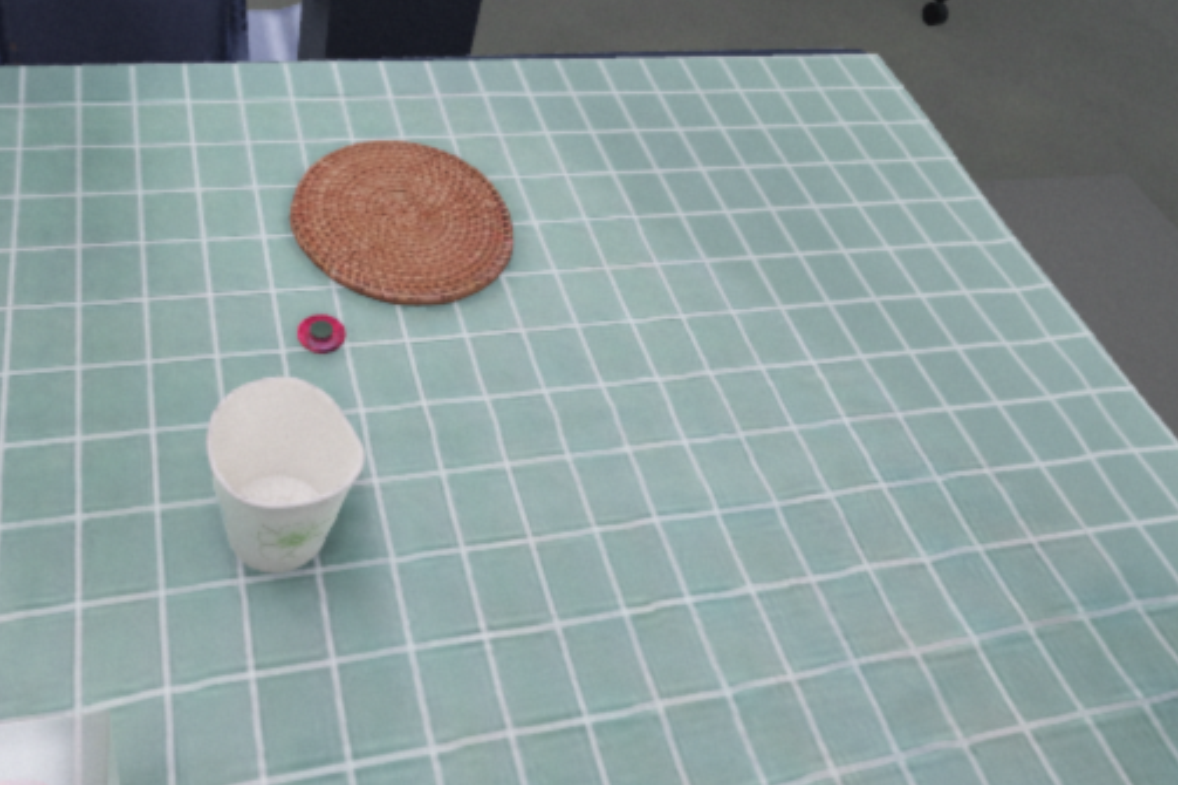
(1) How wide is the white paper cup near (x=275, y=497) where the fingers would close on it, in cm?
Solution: 7.3 cm.
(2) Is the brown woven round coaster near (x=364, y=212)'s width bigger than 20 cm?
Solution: No.
